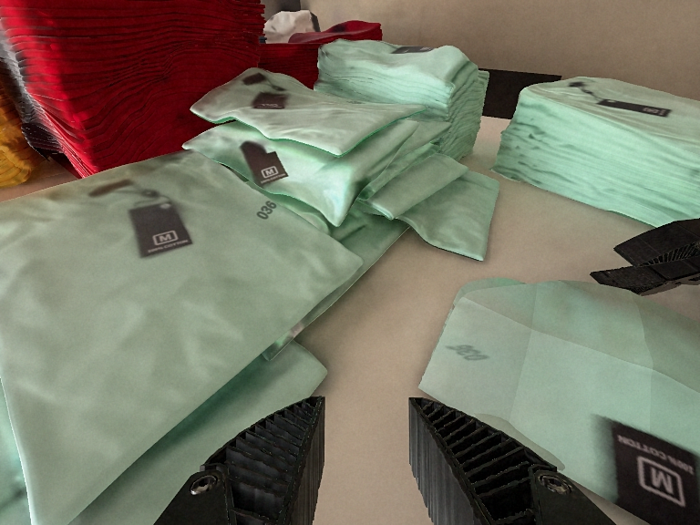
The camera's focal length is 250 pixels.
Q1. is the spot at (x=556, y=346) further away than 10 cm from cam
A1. Yes

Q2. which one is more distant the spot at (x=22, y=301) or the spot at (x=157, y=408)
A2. It's the spot at (x=22, y=301).

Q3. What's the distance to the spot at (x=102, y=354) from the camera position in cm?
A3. The spot at (x=102, y=354) sits about 19.0 cm away.

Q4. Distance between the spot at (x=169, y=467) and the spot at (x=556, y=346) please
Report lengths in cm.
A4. Looks like 30.9 cm.

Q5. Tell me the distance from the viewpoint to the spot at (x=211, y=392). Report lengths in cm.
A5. Its depth is about 18.3 cm.

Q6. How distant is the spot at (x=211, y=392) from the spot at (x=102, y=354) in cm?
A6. That's roughly 9.0 cm.

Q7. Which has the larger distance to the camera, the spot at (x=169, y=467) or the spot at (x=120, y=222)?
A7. The spot at (x=120, y=222) is more distant.

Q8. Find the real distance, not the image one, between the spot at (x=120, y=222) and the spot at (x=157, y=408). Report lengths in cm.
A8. Roughly 22.8 cm in a straight line.

